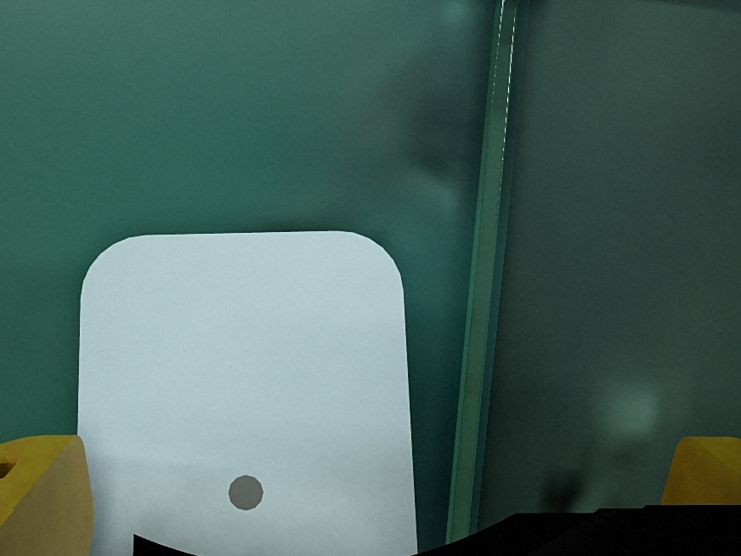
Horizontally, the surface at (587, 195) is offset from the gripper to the right.
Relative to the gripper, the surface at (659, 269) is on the right.
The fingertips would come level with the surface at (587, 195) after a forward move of six centimetres.
